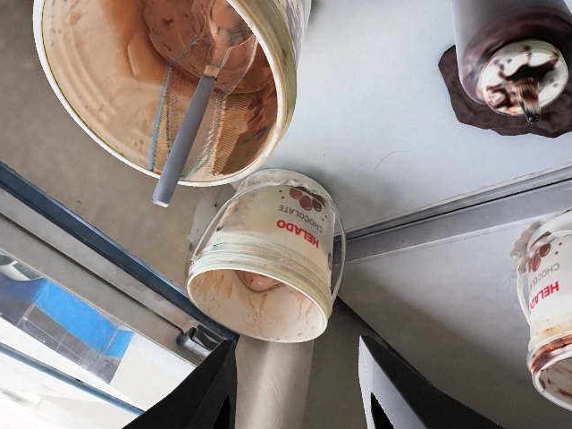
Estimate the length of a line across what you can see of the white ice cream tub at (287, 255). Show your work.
Real size ≈ 25.9 cm
Edge pixels: (244, 335), (294, 172)
Size in pixels = sqrt((294 - 244)^2 + (335 - 172)^2) = 170 px
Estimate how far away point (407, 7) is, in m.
0.383
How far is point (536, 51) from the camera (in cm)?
19.5
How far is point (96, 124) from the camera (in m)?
0.352
